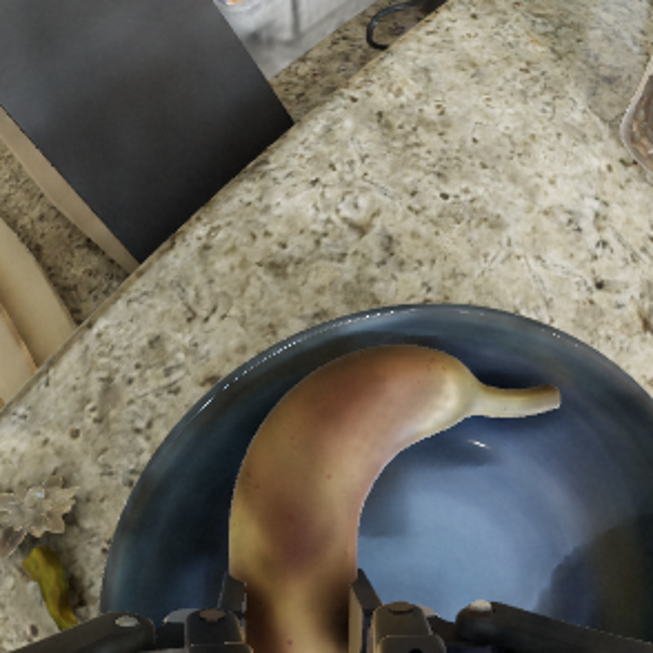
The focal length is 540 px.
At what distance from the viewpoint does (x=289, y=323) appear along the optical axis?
9.09 inches

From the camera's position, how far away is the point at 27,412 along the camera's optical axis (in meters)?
0.219

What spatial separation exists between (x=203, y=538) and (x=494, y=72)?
0.934ft

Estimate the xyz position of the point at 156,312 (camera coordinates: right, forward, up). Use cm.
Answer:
(-7.6, 23.5, 0.7)

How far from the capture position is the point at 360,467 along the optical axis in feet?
0.476

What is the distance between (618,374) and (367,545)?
0.104 meters

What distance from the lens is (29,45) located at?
216mm

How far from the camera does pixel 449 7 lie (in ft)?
1.020

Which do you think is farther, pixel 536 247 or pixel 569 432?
pixel 536 247

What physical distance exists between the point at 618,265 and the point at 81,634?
0.256 meters

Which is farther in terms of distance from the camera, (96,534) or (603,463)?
(96,534)

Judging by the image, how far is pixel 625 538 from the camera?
0.163 m

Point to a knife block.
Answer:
(109,152)

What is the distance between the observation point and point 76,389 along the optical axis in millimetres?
222

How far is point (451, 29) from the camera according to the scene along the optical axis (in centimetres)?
30.2

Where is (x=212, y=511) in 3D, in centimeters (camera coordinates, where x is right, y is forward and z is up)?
(-3.8, 17.4, -6.3)

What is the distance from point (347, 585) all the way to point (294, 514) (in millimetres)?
26

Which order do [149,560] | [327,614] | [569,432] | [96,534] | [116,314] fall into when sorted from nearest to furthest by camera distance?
[327,614]
[149,560]
[569,432]
[96,534]
[116,314]
